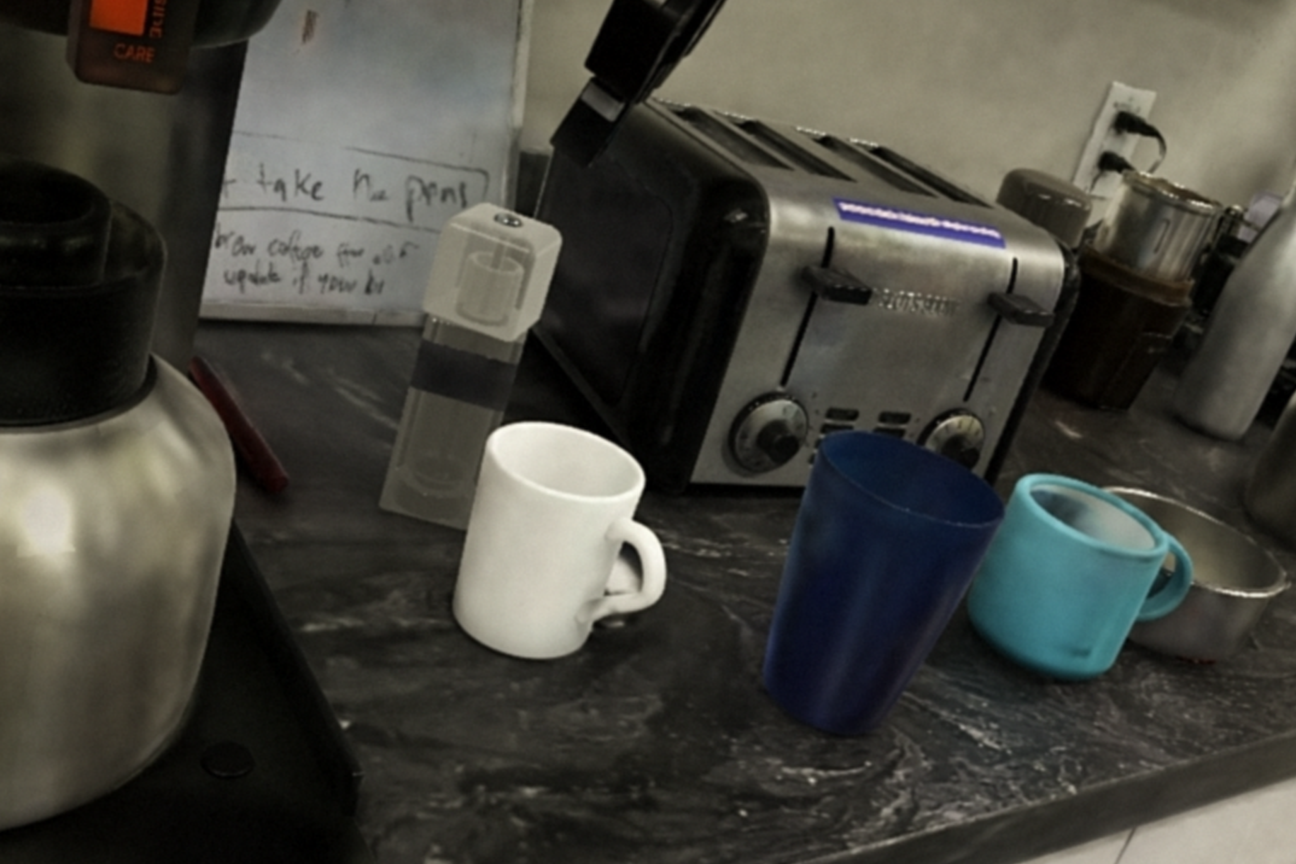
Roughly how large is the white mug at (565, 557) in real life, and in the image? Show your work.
Actual span ≈ 10.3 cm
Edge pixels: (544, 658), (592, 434)
Apparent span = √((592 - 544)² + (658 - 434)²) = 229 px
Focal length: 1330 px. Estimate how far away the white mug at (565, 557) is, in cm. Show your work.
Distance from the camera = focal length · actual span / apparent span = 1330 · 10.3 / 229 = 59.8 cm
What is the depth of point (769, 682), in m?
0.612
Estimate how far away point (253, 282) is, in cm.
81.8
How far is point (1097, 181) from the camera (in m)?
1.398
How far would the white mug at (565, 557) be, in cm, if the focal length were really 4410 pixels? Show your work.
Distance from the camera = focal length · actual span / apparent span = 4410 · 10.3 / 229 = 198.4 cm
